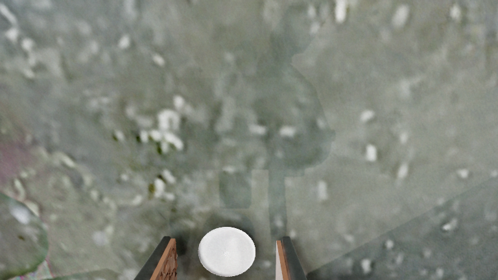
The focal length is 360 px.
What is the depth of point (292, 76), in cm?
15.3
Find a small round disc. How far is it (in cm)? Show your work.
Pixel: (237, 249)
Opposite edges: (198, 251), (255, 251)
Apparent size = 255 - 198 = 57 px
Real size ~ 2.7 cm
Distance from the camera = focal length * real size / apparent size = 360 * 2.7 / 57 = 17.1 cm
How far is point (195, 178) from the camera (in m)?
0.17
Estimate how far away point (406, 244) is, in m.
0.18
